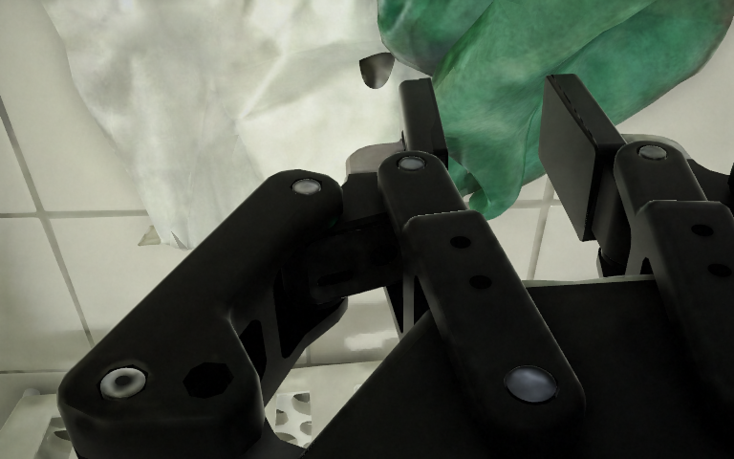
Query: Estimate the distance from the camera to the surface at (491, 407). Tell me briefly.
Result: The camera is 78 mm from the surface at (491, 407).
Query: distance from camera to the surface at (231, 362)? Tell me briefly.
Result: Maybe 90 mm.
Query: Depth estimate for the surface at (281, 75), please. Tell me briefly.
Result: The surface at (281, 75) sits about 271 mm away.
